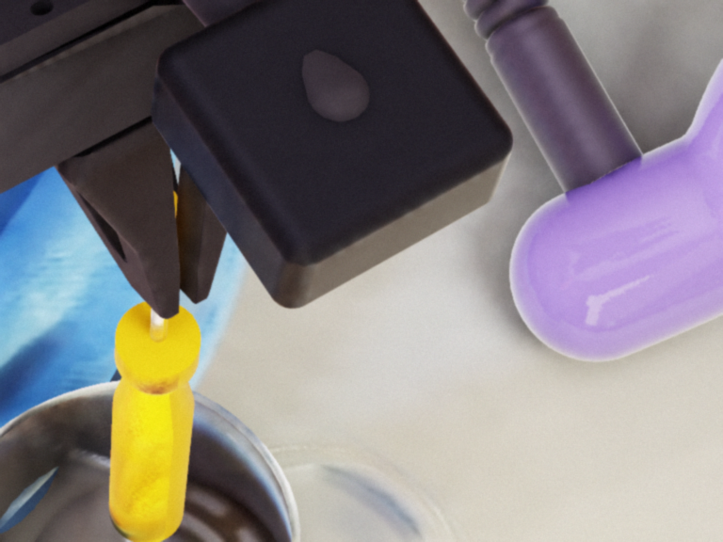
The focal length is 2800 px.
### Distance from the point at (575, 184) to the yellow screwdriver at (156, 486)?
Roughly 171mm

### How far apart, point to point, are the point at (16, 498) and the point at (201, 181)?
Roughly 292mm

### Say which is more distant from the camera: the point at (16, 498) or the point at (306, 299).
The point at (16, 498)

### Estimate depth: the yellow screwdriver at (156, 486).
Roughly 638mm

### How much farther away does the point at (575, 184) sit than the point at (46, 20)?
Roughly 287mm

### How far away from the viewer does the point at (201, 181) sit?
Roughly 433mm

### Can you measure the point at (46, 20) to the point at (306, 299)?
Roughly 73mm

